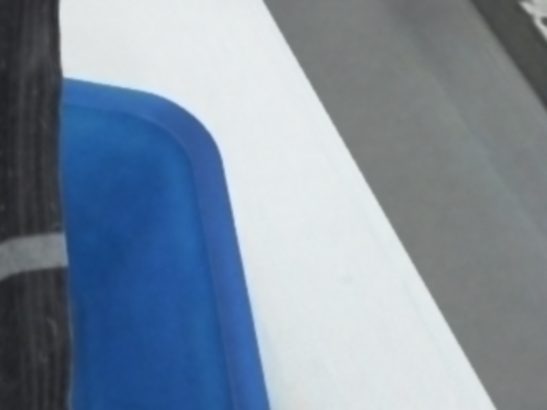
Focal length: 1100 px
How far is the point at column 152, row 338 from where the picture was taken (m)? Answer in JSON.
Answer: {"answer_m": 0.341}
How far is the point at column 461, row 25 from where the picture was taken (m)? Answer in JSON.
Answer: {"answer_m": 1.937}
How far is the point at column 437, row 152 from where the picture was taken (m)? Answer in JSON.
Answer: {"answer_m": 1.697}
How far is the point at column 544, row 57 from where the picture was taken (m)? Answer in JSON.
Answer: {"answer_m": 1.970}
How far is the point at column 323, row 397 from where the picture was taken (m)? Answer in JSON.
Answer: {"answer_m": 0.406}
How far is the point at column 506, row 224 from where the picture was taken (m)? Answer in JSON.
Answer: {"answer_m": 1.652}
